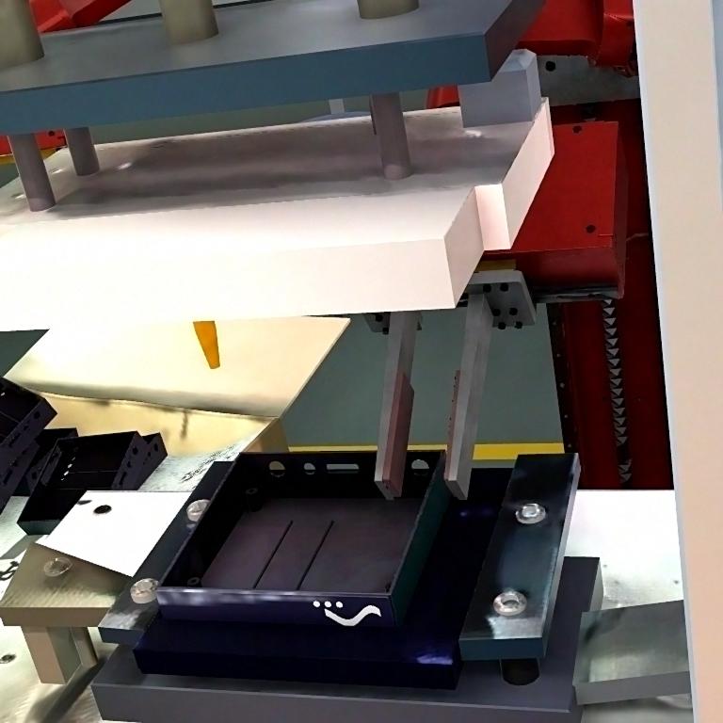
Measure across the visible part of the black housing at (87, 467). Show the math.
Actual size ≈ 13.3 cm
Opposite edges: (27, 500), (143, 438)
Apparent size = √((143 − 27)² + (500 − 438)²) = 132 px
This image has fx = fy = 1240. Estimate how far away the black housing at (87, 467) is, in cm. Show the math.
Depth = focal length × actual size / apparent size = 1240 × 13.3 / 132 = 124.9 cm
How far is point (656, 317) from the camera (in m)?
1.368
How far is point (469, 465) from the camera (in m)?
0.544
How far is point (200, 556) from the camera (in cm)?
57.3
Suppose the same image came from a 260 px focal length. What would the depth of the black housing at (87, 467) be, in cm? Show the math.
Depth = focal length × actual size / apparent size = 260 × 13.3 / 132 = 26.2 cm
